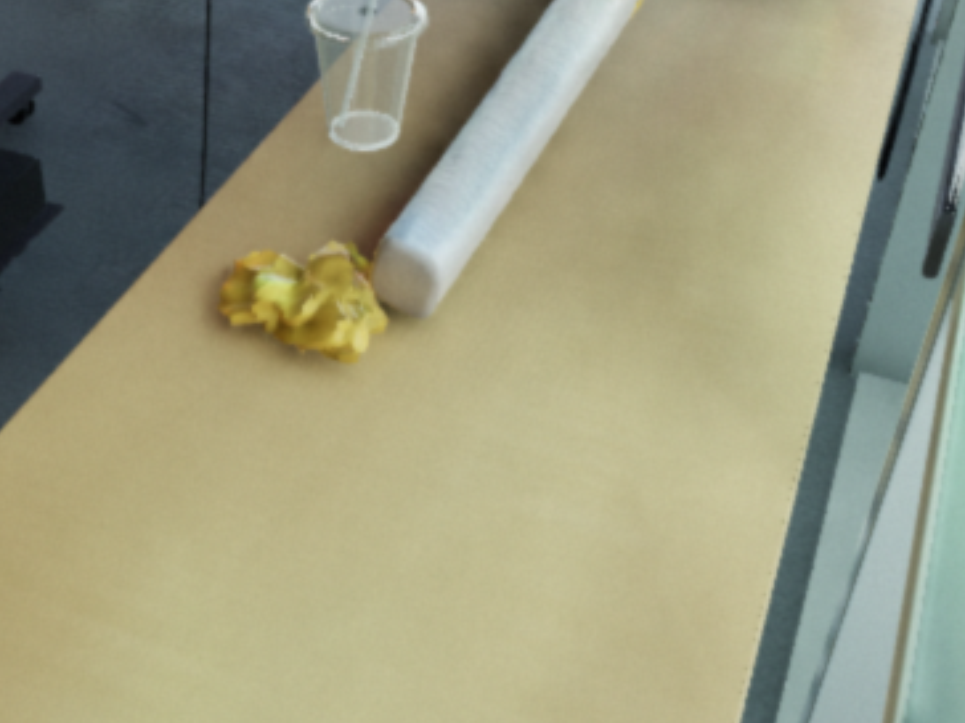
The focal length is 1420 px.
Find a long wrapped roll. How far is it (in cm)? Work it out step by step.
Position in the image: (542, 86)
Edges: (521, 47), (583, 89)
Size in the image = √((583 − 521)² + (89 − 47)²) = 75 px
Real size ≈ 6.3 cm
Distance from the camera = focal length × real size / size in the image = 1420 × 6.3 / 75 = 119.3 cm
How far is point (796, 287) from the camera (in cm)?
101.0
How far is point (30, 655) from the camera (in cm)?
74.9
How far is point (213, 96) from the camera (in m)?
2.602
